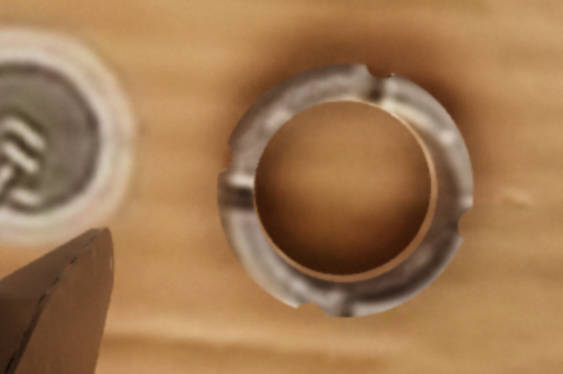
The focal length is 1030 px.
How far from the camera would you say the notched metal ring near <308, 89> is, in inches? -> about 6.1 inches
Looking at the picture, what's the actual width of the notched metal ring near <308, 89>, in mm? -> about 36 millimeters
